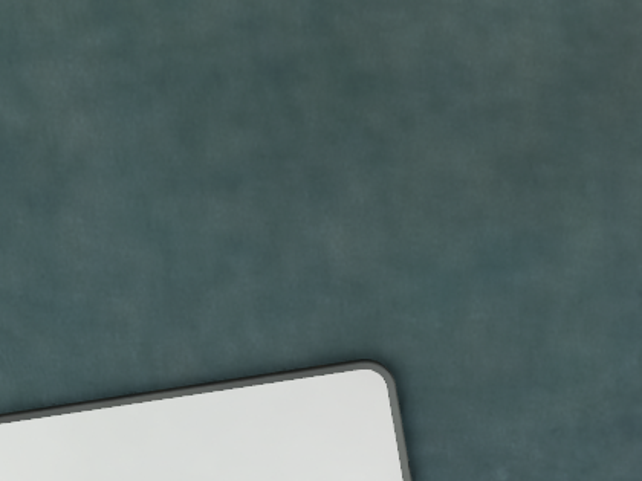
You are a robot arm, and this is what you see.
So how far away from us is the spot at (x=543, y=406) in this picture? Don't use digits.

Four hundred sixty-one millimetres.

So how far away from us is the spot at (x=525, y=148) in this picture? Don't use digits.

Four hundred forty-one millimetres.

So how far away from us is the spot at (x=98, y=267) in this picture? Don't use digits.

Four hundred sixty-seven millimetres.

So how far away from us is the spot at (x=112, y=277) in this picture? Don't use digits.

Four hundred sixty-seven millimetres.

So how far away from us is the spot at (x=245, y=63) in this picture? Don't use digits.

Four hundred forty-four millimetres.

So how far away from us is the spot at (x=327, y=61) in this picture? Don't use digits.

Four hundred forty-one millimetres.

